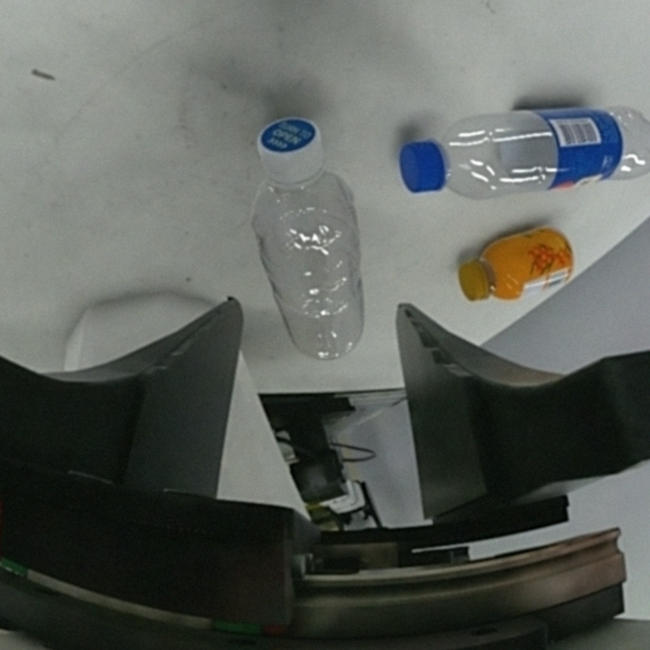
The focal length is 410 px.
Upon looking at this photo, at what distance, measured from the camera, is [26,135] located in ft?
0.490

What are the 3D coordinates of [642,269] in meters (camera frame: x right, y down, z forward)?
(0.539, -0.074, 0.536)

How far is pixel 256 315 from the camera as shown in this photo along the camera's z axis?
37.2 cm

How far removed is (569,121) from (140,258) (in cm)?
30.5

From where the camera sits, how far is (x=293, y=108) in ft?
0.630

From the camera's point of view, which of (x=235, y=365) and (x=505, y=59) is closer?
(x=235, y=365)

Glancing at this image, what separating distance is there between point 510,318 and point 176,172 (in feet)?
1.930

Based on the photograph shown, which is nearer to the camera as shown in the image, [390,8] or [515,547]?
[390,8]

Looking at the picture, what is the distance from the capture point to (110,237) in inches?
9.15

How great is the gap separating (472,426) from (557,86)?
0.898 ft

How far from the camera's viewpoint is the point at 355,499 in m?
0.737

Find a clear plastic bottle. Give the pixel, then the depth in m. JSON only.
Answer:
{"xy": [326, 235], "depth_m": 0.203}

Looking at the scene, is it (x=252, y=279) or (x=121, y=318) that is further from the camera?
(x=252, y=279)

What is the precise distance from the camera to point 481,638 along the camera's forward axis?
0.024m

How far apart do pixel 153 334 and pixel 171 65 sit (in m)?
0.184

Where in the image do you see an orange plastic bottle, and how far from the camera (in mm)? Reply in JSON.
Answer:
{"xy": [530, 260], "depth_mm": 348}

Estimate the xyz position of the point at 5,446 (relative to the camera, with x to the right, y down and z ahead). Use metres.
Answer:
(-0.041, 0.017, 0.040)

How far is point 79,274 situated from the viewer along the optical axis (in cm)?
25.1

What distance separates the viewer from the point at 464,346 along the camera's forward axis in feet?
0.320
